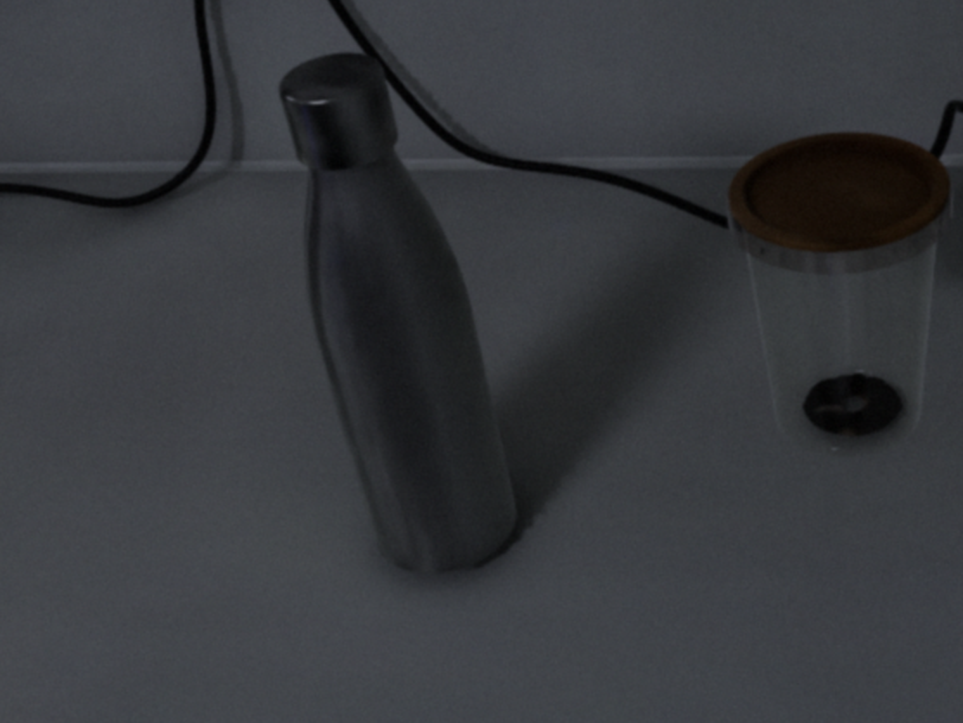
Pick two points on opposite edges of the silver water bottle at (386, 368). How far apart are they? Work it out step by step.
Actual span ~ 6.9 cm
Edges: (328, 383), (480, 345)
Span in pixels = sqrt((480 - 328)**2 + (383 - 345)**2) = 157 px
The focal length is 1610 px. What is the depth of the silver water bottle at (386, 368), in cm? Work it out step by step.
Distance = focal length * actual span / span in pixels = 1610 * 6.9 / 157 = 70.8 cm
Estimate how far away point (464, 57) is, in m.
1.04
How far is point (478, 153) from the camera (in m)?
1.05
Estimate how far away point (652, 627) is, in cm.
72.2
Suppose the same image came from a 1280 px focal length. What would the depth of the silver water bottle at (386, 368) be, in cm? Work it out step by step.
Distance = focal length * actual span / span in pixels = 1280 * 6.9 / 157 = 56.3 cm
